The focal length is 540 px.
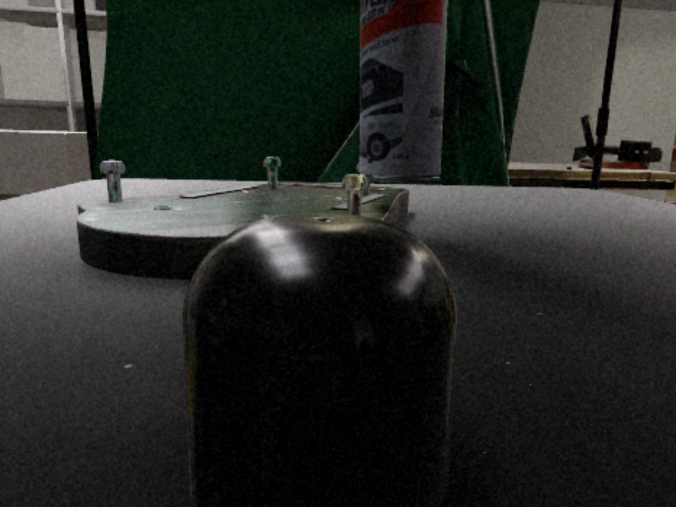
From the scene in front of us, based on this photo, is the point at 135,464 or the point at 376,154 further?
the point at 376,154

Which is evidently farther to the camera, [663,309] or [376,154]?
[376,154]

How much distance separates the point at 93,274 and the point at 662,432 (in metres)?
0.239

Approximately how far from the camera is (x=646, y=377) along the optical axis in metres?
0.154

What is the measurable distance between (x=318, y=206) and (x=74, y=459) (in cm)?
25.4

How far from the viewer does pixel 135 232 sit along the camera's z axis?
0.257 m

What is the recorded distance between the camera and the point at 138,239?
25.5cm

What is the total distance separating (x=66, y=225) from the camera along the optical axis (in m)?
0.390

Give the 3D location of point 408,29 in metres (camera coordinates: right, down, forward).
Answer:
(0.041, -0.127, 0.313)

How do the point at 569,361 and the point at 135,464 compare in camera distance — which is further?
the point at 569,361

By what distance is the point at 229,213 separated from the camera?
1.044 ft

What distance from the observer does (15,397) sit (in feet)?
0.476

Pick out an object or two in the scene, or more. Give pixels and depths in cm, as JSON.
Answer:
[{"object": "black cap", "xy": [364, 303], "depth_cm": 8.3}]

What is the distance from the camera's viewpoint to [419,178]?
0.331m

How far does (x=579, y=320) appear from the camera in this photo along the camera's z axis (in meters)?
0.204

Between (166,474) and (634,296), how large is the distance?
0.697 feet

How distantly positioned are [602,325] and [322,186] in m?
0.334

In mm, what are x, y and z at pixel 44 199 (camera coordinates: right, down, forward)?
(-262, -48, 519)
